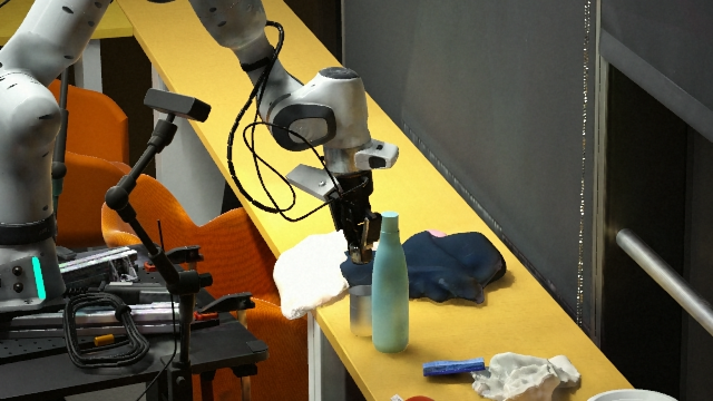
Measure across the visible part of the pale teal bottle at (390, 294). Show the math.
Physical span ≈ 26.7 cm
Edge pixels: (390, 211), (390, 353)
Span in the image = 353 - 211 = 142 px
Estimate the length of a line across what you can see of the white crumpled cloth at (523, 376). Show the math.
Physical span ≈ 19.8 cm
Edge pixels: (472, 376), (580, 376)
Span in the image = 580 - 472 = 108 px
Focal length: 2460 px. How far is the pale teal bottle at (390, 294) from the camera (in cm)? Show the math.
Distance = focal length · physical span / span in the image = 2460 · 26.7 / 142 = 462.5 cm
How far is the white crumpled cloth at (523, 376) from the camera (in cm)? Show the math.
Distance = focal length · physical span / span in the image = 2460 · 19.8 / 108 = 451.0 cm
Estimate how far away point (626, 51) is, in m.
4.377
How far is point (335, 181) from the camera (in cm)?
427.9
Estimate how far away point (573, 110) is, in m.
4.722
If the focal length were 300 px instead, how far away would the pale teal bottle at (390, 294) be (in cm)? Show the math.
Distance = focal length · physical span / span in the image = 300 · 26.7 / 142 = 56.4 cm
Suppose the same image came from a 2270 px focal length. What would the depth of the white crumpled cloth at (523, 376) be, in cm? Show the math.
Distance = focal length · physical span / span in the image = 2270 · 19.8 / 108 = 416.2 cm
